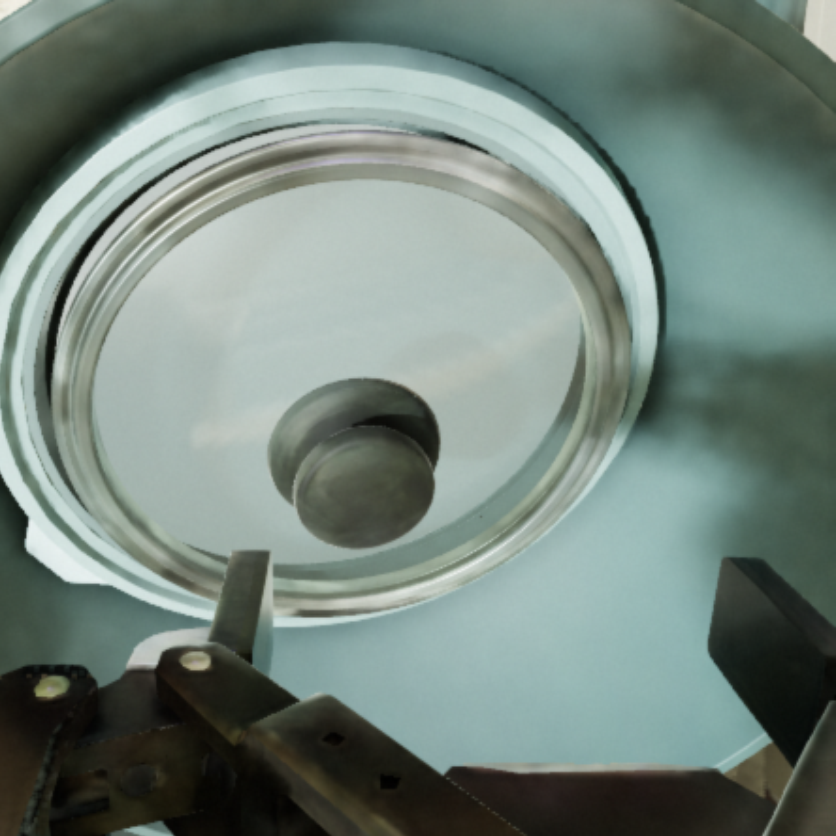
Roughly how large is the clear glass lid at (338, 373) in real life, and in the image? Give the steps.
Real size ≈ 18.4 cm
Opposite edges: (52, 373), (630, 373)
Size in the image = 630 - 52 = 578 px
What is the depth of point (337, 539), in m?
0.260
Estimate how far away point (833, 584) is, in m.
0.254
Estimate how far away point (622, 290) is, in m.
0.263
